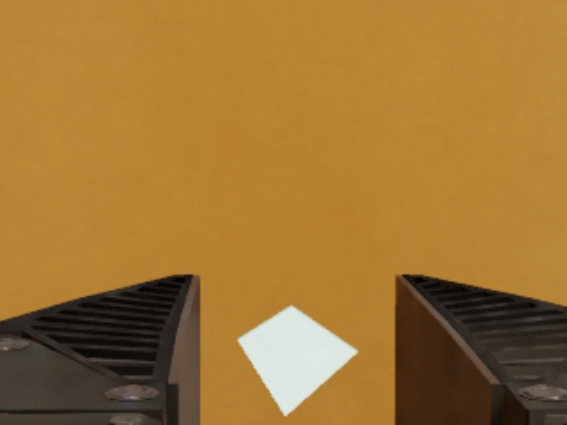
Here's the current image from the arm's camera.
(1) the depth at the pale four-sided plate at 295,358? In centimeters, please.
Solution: Roughly 19 centimeters.
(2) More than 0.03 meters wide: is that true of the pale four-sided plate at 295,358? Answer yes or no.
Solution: no
